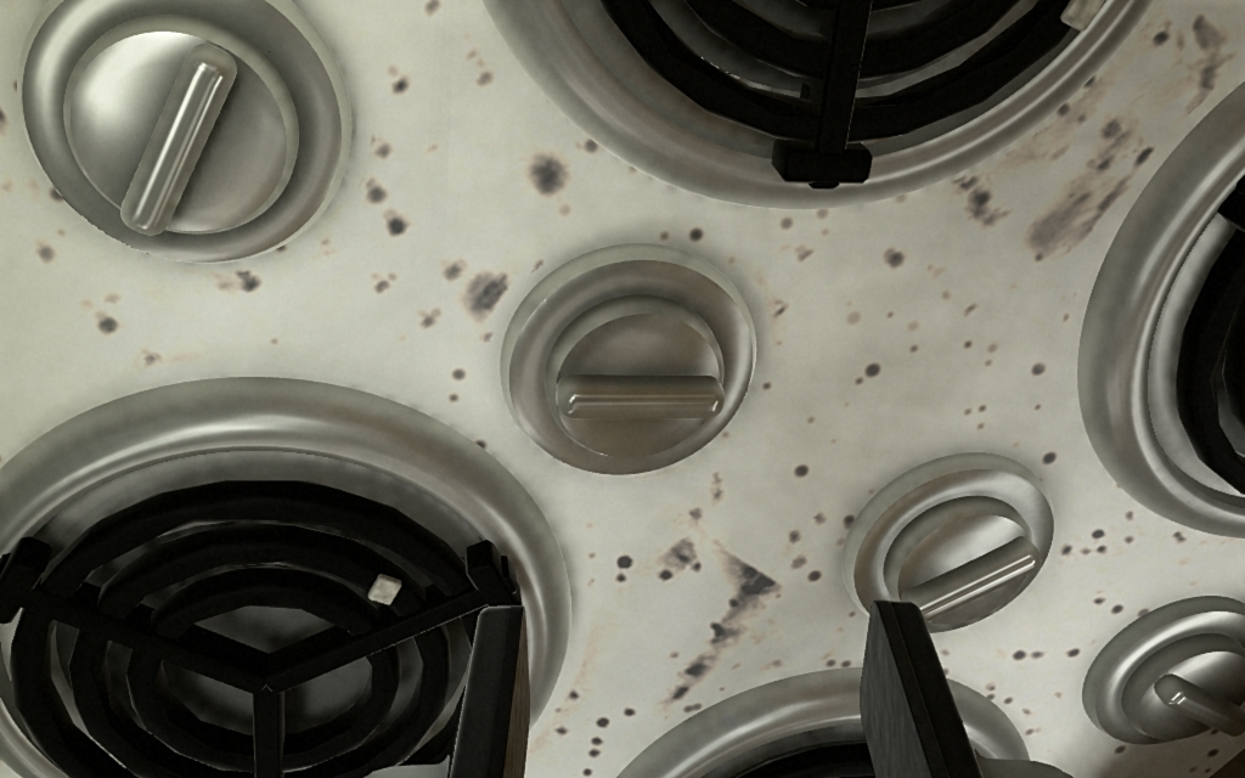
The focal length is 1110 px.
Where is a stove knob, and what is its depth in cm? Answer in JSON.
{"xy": [659, 365], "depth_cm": 21.5}
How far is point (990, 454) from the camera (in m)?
0.26
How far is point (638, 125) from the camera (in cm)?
19.2
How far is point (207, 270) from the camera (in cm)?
20.3
